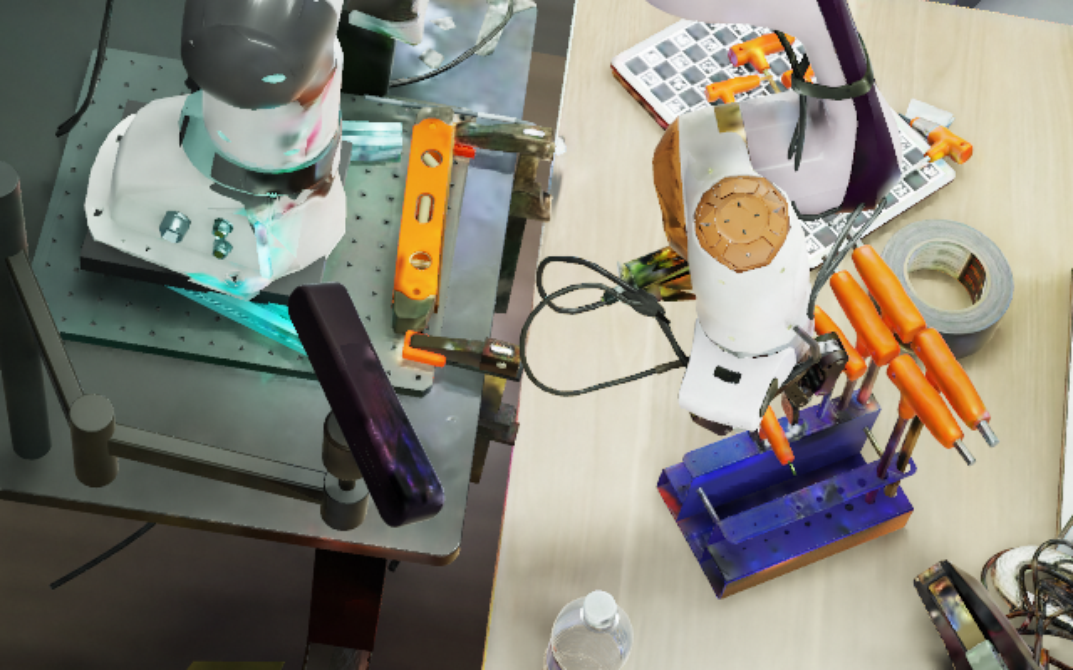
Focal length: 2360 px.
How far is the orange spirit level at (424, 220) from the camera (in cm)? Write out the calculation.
Physical size ~ 3.8 cm
Endpoints: (402, 218), (445, 222)
Size in the image = sqrt((445 - 402)**2 + (222 - 218)**2) = 43 px
Distance = focal length * physical size / size in the image = 2360 * 3.8 / 43 = 208.6 cm
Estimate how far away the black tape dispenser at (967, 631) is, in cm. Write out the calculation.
Physical size ~ 6.0 cm
Endpoints: (945, 647), (1000, 608)
Size in the image = sqrt((1000 - 945)**2 + (647 - 608)**2) = 67 px
Distance = focal length * physical size / size in the image = 2360 * 6.0 / 67 = 211.3 cm
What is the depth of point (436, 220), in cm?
206.0
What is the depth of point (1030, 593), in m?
2.07
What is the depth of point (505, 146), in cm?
213.0
